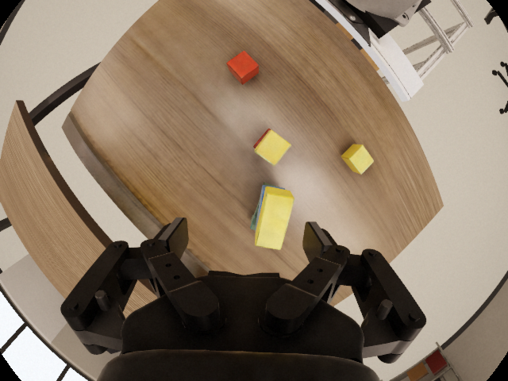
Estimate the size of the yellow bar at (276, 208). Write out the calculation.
True size ≈ 6.5 cm
Edges: (267, 247), (281, 188)
Size in the image = sqrt((281 - 267)^2 + (247 - 188)^2) = 61 px
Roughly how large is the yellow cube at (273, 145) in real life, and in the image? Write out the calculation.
True size ≈ 3.1 cm
Edges: (264, 158), (281, 136)
Size in the image = sqrt((281 - 264)^2 + (158 - 136)^2) = 28 px
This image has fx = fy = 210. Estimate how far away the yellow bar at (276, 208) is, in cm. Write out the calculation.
Distance = focal length * true size / size in the image = 210 * 6.5 / 61 = 22.4 cm
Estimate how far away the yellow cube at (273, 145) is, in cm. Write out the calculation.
Distance = focal length * true size / size in the image = 210 * 3.1 / 28 = 23.2 cm
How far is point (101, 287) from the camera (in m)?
0.06
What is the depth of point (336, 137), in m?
0.27
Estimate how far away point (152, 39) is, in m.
0.23
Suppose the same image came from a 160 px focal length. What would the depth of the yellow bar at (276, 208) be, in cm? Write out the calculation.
Distance = focal length * true size / size in the image = 160 * 6.5 / 61 = 17.0 cm
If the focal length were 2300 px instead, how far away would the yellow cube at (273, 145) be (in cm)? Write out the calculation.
Distance = focal length * true size / size in the image = 2300 * 3.1 / 28 = 254.6 cm
